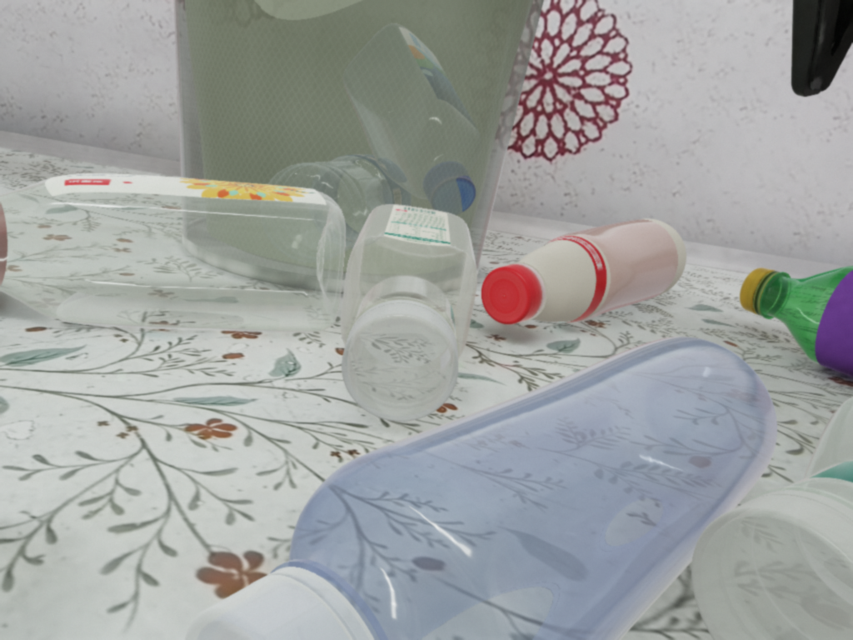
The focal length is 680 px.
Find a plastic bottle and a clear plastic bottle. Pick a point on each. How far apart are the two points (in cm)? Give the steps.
Plastic bottle: pixel (170, 236), depth ≈ 28.3 cm
Clear plastic bottle: pixel (392, 265), depth ≈ 27.6 cm
Gap across the image ≈ 9.4 cm
Depth gap = 28.3 - 27.6 = 0.7 cm
Distance = √(gap across the image² + depth gap²) = √(9.4² + 0.7²) = 9.4 cm
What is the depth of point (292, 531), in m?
0.182
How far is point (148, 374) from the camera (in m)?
0.261
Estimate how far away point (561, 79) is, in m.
0.717
